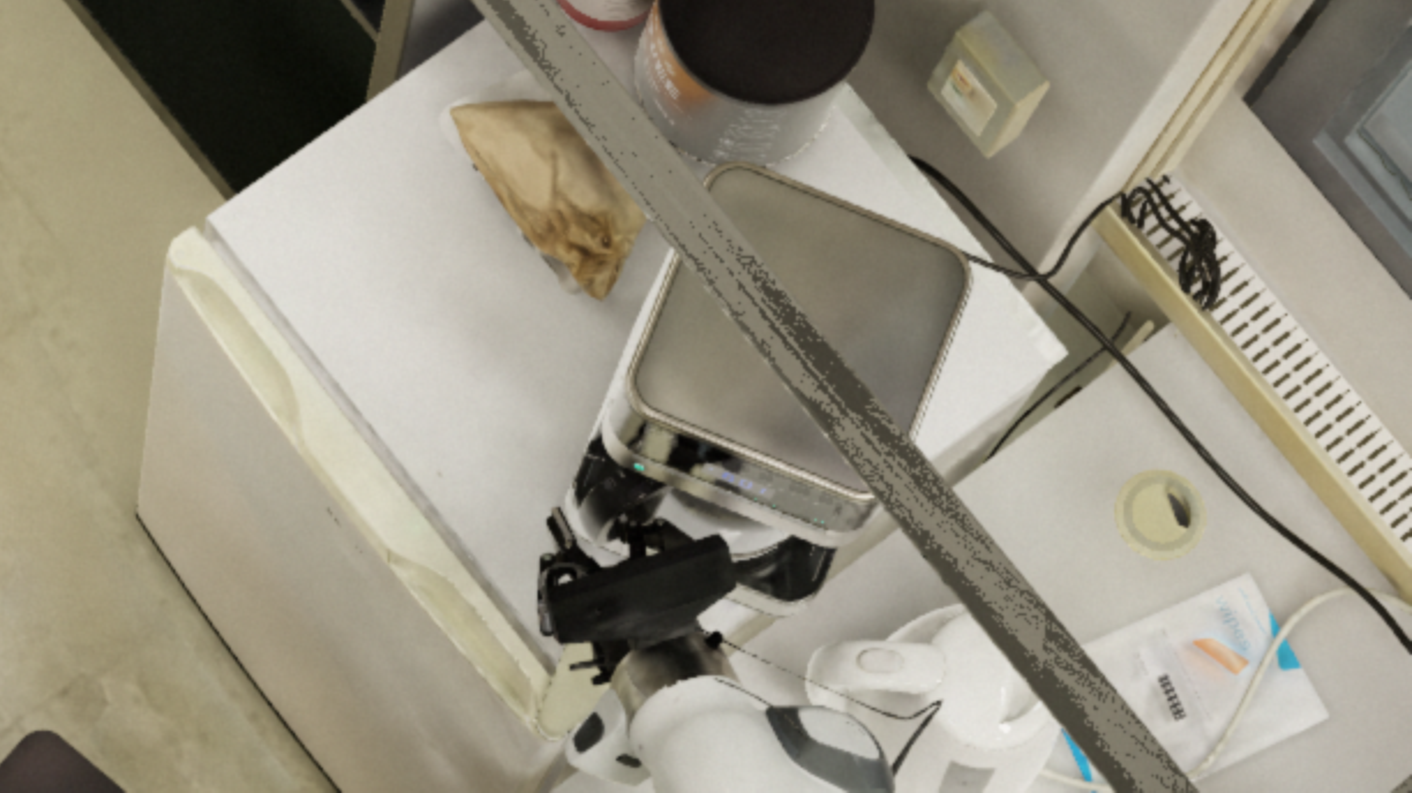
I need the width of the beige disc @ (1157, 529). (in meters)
0.07 metres
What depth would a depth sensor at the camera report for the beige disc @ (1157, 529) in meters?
3.69 metres
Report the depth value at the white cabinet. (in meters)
3.74 metres
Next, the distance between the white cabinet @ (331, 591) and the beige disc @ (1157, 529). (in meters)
0.66 metres
